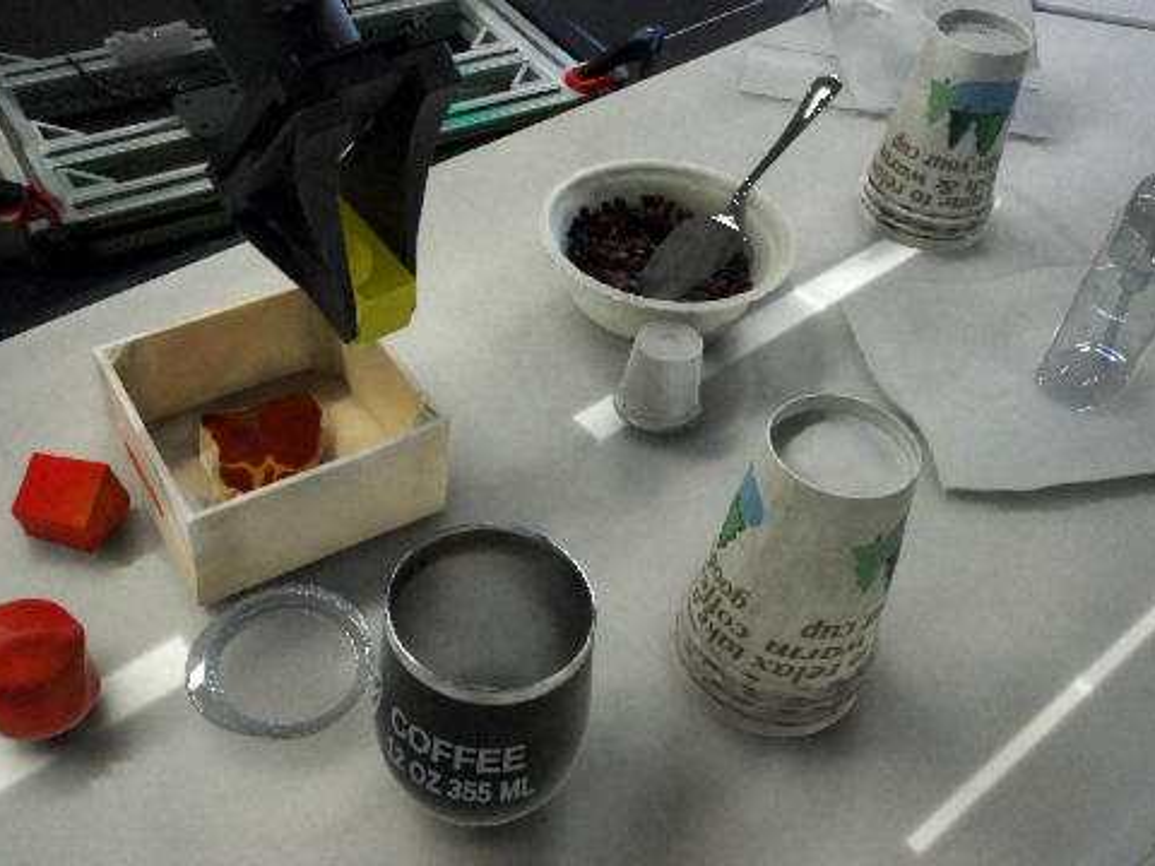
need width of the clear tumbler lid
approx. 8.3 cm

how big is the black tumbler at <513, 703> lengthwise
approx. 11.8 cm

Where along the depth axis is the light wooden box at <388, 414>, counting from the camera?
approx. 65.8 cm

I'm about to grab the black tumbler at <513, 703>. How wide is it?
approx. 8.2 cm

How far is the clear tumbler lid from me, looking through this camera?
approx. 56.7 cm

